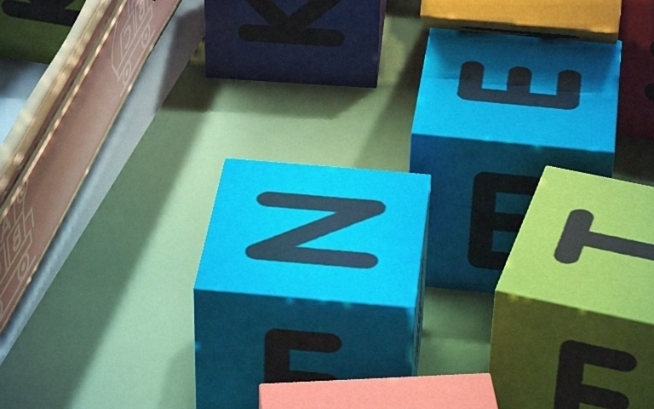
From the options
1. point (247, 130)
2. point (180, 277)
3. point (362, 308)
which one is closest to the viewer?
point (362, 308)

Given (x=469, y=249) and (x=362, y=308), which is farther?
(x=469, y=249)

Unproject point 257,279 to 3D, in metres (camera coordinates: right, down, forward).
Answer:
(-0.015, 0.017, 0.508)

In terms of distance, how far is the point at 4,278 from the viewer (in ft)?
1.841

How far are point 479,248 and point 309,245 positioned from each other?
6.9 centimetres

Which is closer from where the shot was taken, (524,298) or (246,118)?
(524,298)

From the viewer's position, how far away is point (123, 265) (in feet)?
1.926

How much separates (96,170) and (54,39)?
0.175 feet

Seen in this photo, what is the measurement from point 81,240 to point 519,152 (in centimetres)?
12.0

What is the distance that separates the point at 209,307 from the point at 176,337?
0.059m

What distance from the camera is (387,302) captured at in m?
0.503

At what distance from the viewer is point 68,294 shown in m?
0.577

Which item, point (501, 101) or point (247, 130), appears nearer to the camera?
point (501, 101)

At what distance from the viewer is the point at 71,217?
60.5 centimetres

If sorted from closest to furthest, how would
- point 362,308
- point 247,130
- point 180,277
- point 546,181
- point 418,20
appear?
point 362,308 < point 546,181 < point 180,277 < point 247,130 < point 418,20

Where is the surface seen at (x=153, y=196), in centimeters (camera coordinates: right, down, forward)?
(-4.6, -0.2, 61.0)

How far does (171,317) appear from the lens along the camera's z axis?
0.571 m

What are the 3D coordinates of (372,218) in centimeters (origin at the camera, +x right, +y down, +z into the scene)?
(1.0, 0.3, 52.7)

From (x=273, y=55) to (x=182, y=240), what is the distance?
0.077 m

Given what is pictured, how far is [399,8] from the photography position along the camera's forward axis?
68.5 cm

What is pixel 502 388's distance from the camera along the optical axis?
52.3cm

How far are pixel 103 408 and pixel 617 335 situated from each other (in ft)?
0.412

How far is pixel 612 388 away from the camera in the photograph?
1.684ft
